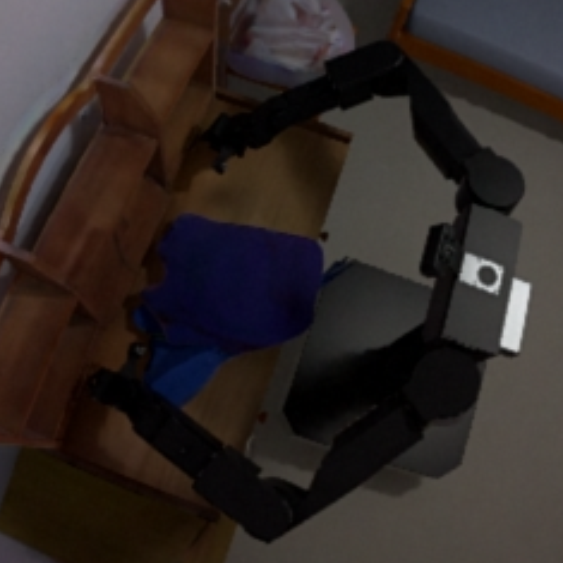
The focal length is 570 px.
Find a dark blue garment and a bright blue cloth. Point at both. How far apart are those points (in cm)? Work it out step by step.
Dark blue garment: pixel (238, 305), depth ~ 114.8 cm
Bright blue cloth: pixel (166, 377), depth ~ 110.0 cm
Offset in the image plane ~ 20.2 cm
Depth offset = 114.8 - 110.0 = 4.8 cm
Total distance = sqrt(offset in the image plane**2 + depth offset**2) = sqrt(20.2**2 + 4.8**2) = 20.8 cm
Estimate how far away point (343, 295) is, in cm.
183.2
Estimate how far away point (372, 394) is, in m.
1.74
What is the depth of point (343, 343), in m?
1.78
